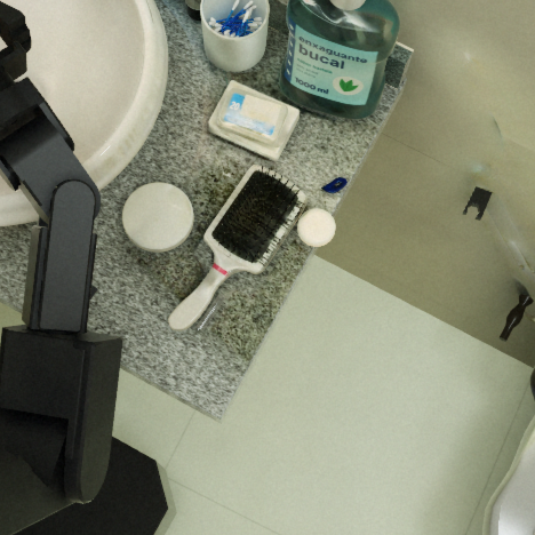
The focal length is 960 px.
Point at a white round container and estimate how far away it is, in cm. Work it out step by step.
Position in the image: (319, 229)
Edge pixels: (303, 241), (330, 213)
Size in pixels = √((330 − 303)² + (241 − 213)²) = 39 px
Physical size ≈ 4.7 cm
Distance = focal length × physical size ÷ size in pixels = 960 × 4.7 ÷ 39 = 115.7 cm
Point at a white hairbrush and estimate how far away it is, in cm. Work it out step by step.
Position in the image: (261, 207)
Edge pixels: (181, 331), (284, 177)
Size in pixels = √((284 − 181)² + (331 − 177)²) = 185 px
Physical size ≈ 22.7 cm
Distance = focal length × physical size ÷ size in pixels = 960 × 22.7 ÷ 185 = 117.8 cm
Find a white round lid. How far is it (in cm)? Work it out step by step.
Position in the image: (157, 218)
Edge pixels: (126, 233), (190, 201)
Size in pixels = √((190 − 126)² + (233 − 201)²) = 72 px
Physical size ≈ 8.6 cm
Distance = focal length × physical size ÷ size in pixels = 960 × 8.6 ÷ 72 = 114.7 cm
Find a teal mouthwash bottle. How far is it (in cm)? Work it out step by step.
Position in the image: (335, 78)
Edge pixels: (287, 50), (386, 61)
Size in pixels = √((386 − 287)² + (61 − 50)²) = 100 px
Physical size ≈ 11.9 cm
Distance = focal length × physical size ÷ size in pixels = 960 × 11.9 ÷ 100 = 114.2 cm
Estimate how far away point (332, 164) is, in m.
1.193
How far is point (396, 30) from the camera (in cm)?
104.7
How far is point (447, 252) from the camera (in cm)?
168.1
